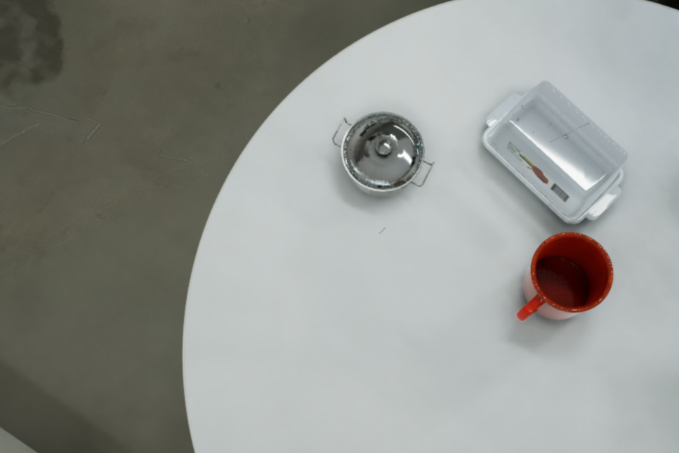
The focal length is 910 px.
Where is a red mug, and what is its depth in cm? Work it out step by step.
Position in the image: (564, 286)
Opposite edges: (526, 271), (609, 291)
Span in the image = sqrt((609 - 526)^2 + (291 - 271)^2) = 85 px
Physical span ≈ 10.1 cm
Distance = focal length * physical span / span in the image = 910 * 10.1 / 85 = 108.1 cm
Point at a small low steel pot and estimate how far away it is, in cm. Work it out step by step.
Position in the image: (376, 192)
Opposite edges: (366, 114), (401, 190)
Span in the image = sqrt((401 - 366)^2 + (190 - 114)^2) = 84 px
Physical span ≈ 10.3 cm
Distance = focal length * physical span / span in the image = 910 * 10.3 / 84 = 111.6 cm
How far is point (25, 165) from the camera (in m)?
1.86
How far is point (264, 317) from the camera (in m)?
1.07
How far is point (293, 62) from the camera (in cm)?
192.2
